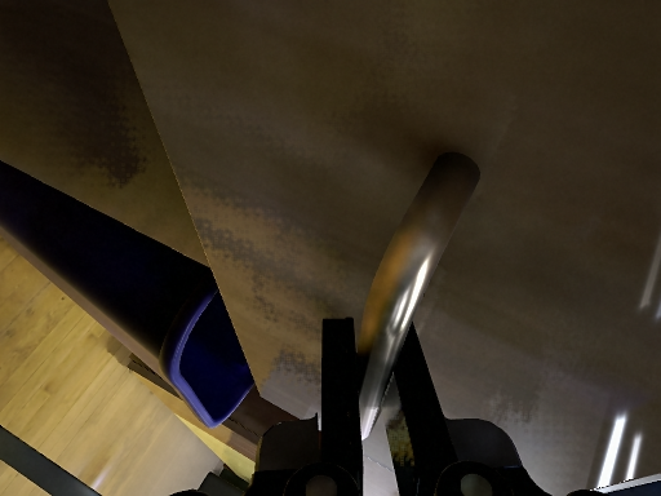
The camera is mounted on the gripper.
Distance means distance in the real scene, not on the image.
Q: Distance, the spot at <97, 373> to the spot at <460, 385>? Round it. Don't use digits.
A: One hundred forty-two centimetres
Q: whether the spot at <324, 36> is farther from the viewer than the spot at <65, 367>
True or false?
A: False
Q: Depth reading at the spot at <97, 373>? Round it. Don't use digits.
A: One hundred thirty-six centimetres
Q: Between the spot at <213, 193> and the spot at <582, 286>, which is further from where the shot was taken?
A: The spot at <213, 193>
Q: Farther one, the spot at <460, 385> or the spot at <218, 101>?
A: The spot at <460, 385>
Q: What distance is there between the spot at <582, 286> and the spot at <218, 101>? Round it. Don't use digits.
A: Eight centimetres
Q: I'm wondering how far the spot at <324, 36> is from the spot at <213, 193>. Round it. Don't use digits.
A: Seven centimetres
